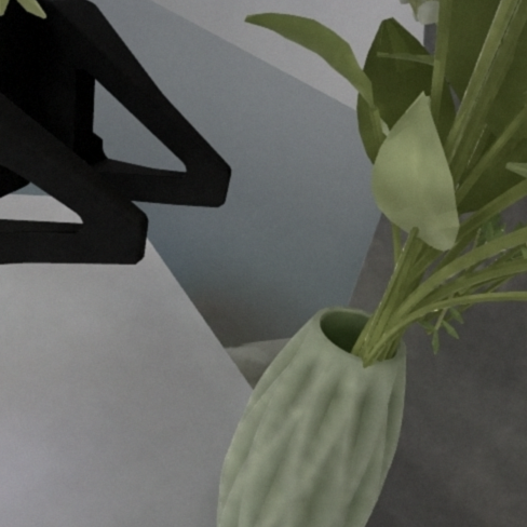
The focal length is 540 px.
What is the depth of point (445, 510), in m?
0.321
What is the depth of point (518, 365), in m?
0.274
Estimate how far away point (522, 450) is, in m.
0.284
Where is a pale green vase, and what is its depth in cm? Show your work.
Location: (285, 494)
Endpoints: (234, 433), (380, 491)
Span in pixels = √((380 - 234)² + (491 - 433)²) = 157 px
Physical span ≈ 5.3 cm
Depth = focal length · physical span / span in pixels = 540 · 5.3 / 157 = 18.2 cm
